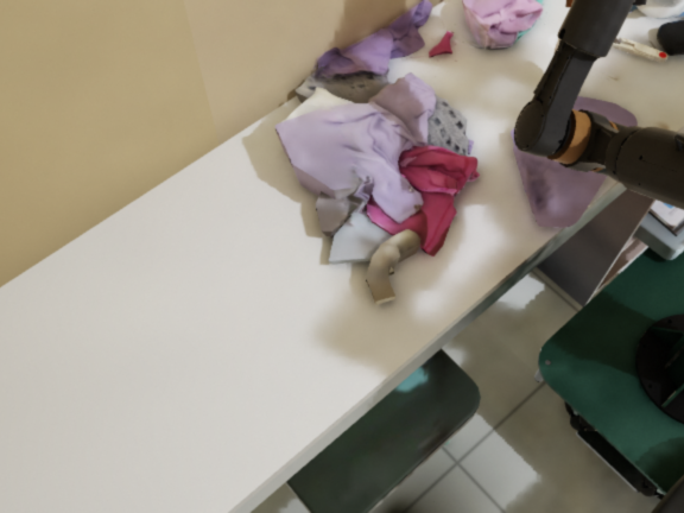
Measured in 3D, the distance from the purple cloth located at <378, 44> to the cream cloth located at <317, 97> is 178mm.
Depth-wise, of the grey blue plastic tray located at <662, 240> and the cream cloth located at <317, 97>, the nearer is the cream cloth.
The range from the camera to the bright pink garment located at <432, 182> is 1042mm.
